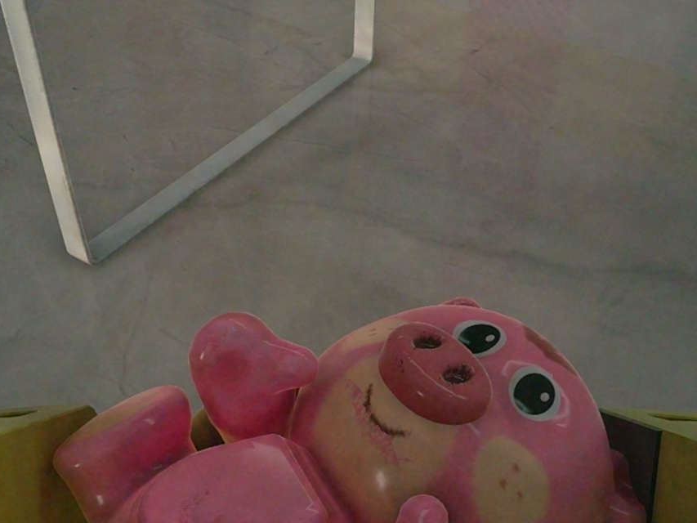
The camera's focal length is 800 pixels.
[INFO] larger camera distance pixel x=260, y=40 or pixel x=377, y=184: Pixel x=260, y=40.
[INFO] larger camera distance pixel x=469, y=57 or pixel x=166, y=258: Pixel x=469, y=57.
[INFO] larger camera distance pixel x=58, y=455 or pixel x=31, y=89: Pixel x=31, y=89.
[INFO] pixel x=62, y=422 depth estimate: 0.089 m.
